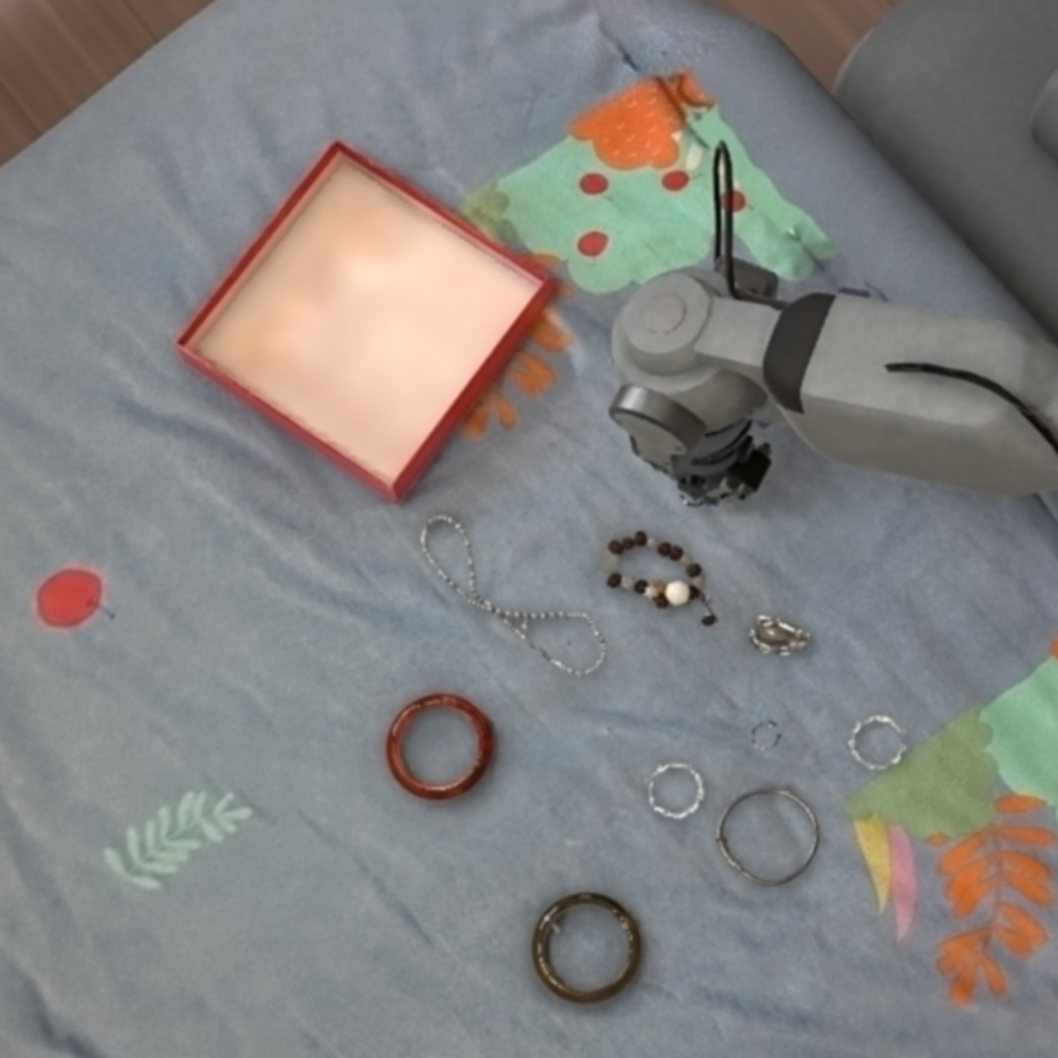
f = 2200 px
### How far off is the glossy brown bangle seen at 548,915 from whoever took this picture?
It's 5 feet away.

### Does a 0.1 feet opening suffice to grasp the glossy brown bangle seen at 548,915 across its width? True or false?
False.

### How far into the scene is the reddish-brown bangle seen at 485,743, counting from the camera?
I'd estimate 5 feet.

